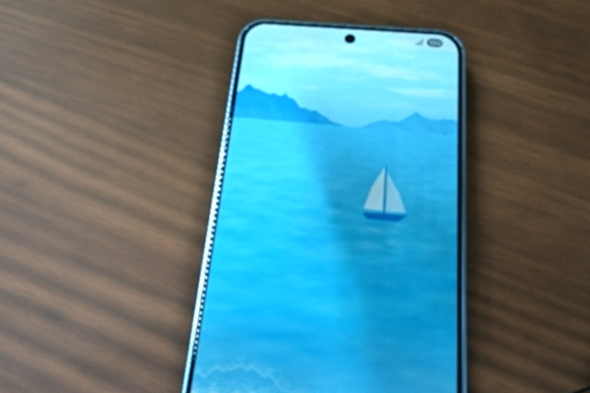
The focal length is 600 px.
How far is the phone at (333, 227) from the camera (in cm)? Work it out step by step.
True size ≈ 7.1 cm
Edges: (208, 227), (465, 227)
Size in pixels = 465 - 208 = 257 px
Depth = focal length · true size / size in pixels = 600 · 7.1 / 257 = 16.6 cm
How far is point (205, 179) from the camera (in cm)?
18.3
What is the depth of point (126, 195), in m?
0.182
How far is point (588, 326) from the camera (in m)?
0.162
